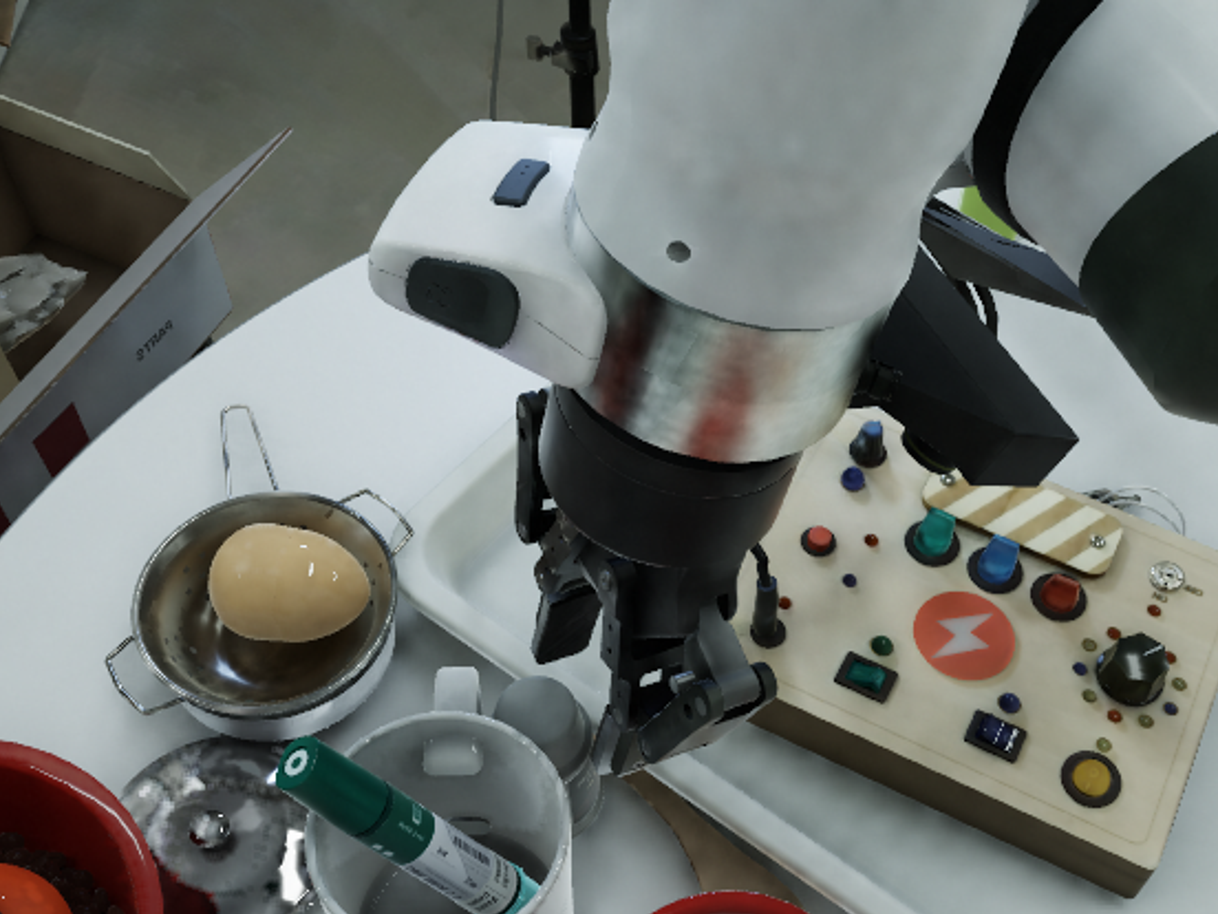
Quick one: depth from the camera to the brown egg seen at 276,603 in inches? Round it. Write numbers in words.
Twenty-two inches.
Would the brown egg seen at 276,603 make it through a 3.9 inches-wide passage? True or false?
True.
